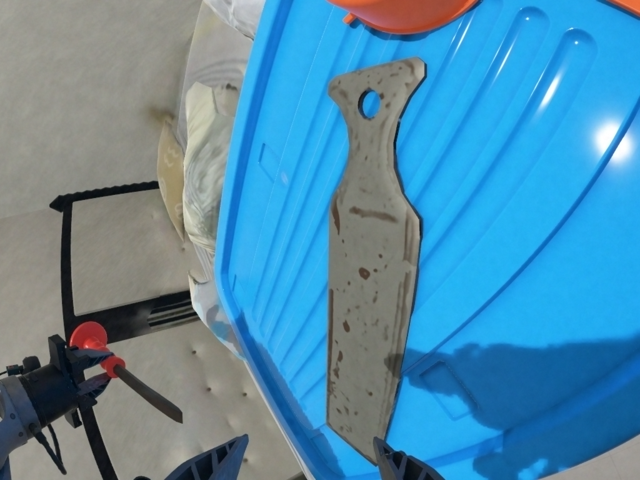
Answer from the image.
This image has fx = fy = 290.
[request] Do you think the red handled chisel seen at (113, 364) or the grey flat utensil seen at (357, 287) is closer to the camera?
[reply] grey flat utensil
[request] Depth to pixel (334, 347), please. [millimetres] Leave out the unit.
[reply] 273
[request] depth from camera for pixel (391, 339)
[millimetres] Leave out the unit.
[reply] 212
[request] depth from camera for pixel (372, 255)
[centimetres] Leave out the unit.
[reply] 21.4
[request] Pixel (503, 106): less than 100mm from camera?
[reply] No
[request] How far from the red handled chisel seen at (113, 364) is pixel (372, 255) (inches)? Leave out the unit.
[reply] 15.4
